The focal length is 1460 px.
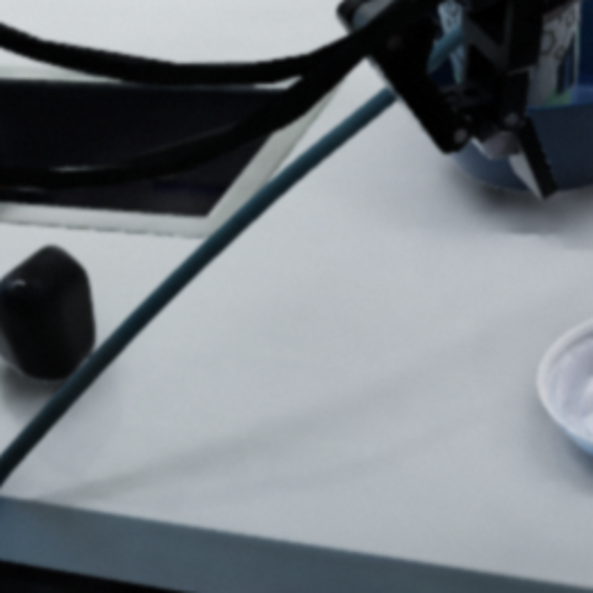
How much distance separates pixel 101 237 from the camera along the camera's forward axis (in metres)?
0.800

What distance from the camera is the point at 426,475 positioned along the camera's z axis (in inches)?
23.61

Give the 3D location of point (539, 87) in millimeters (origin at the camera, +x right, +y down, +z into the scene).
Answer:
(129, -111, 766)

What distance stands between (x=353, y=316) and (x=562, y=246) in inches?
4.39

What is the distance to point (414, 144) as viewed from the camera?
0.828 m

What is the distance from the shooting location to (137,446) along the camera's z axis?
0.647m

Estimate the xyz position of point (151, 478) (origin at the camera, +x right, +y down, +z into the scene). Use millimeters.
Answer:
(-61, 76, 628)

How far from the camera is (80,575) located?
2.170 feet

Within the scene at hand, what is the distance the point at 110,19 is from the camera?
1.056 m

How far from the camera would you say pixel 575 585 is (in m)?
0.539

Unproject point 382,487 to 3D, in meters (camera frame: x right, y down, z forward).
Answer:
(0.035, 0.077, 0.599)

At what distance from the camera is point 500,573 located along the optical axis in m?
0.550

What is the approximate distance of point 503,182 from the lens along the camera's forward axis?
761 mm
